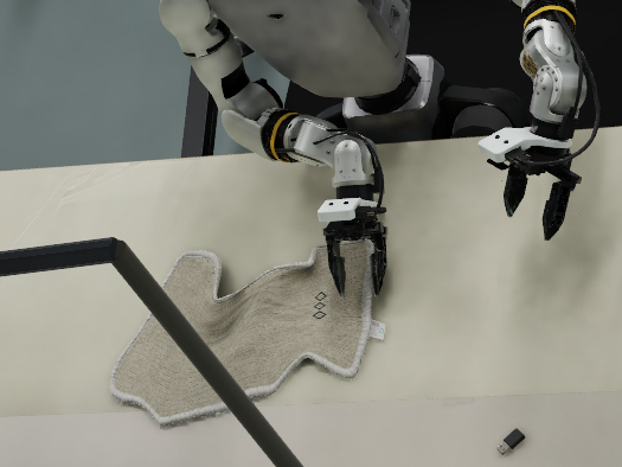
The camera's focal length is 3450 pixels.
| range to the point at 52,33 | 608 centimeters |
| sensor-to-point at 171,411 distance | 447 centimeters |
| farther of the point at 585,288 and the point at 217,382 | the point at 585,288 |
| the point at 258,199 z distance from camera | 462 centimeters |
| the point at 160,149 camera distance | 583 centimeters |
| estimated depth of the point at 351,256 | 450 centimeters |
